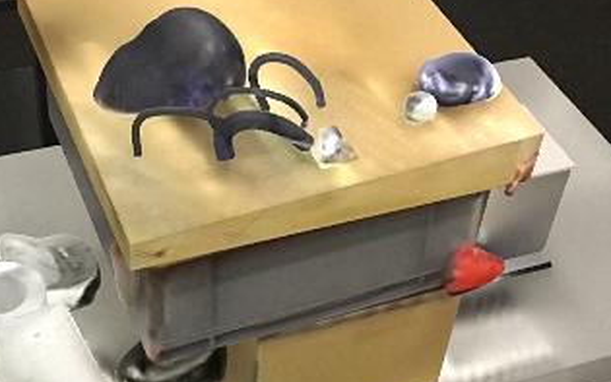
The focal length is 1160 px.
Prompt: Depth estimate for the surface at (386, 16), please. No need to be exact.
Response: The distance from the camera to the surface at (386, 16) is 97 centimeters.

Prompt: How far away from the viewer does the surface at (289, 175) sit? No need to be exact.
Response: The surface at (289, 175) has a depth from the camera of 82 centimeters.

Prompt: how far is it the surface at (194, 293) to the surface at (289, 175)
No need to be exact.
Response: The Euclidean distance from the surface at (194, 293) to the surface at (289, 175) measures 11 centimeters.

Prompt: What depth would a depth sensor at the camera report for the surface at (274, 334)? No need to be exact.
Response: The distance between the lens and the surface at (274, 334) is 91 centimeters.

